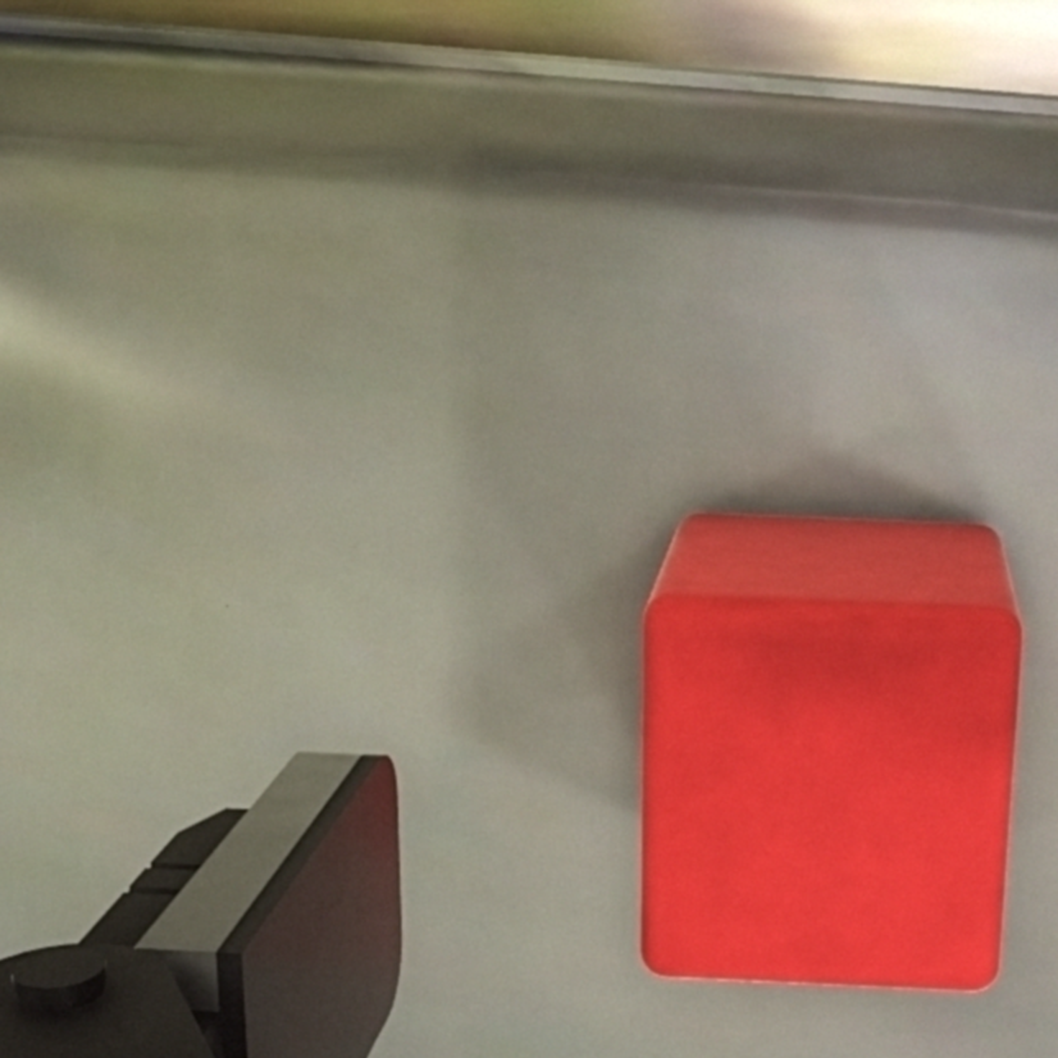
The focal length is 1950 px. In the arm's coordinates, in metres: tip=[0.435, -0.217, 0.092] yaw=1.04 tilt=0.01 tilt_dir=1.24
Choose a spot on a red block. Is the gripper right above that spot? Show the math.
Red block: at (804, 863)
Going straight down, the gripper lands at: (839, 746)
Gap right in the image ≈ -0.003 m
Gap up in the image ≈ -0.012 m
Image right, in the arm's axes = (cos(yaw), sin(yaw)) = (cos(1.04), sin(1.04)) = (0.506, 0.862)
Image up, in the arm's axes = (-sin(yaw), cos(yaw)) = (-0.862, 0.506)
Move = gap right × image right + gap up × image up = -0.003 × (0.506, 0.862) + (-0.012) × (-0.862, 0.506) = (0.009, -0.009) m
New position = tip + move = (0.435, -0.217) + (0.009, -0.009) = (0.444, -0.226) m
Distance to move = √(0.009² + (-0.009)²) = 0.013 m
Lined up (within 0.02 m)? 0.013 < 0.02, so yes
